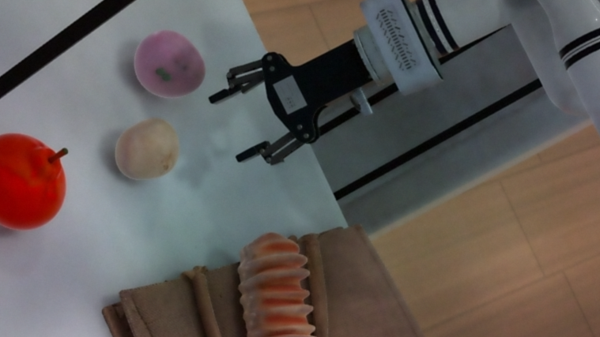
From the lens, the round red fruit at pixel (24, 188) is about 1.61 meters away.
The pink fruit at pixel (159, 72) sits 1.82 meters from the camera.
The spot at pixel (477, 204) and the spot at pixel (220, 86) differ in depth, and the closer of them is the spot at pixel (220, 86).
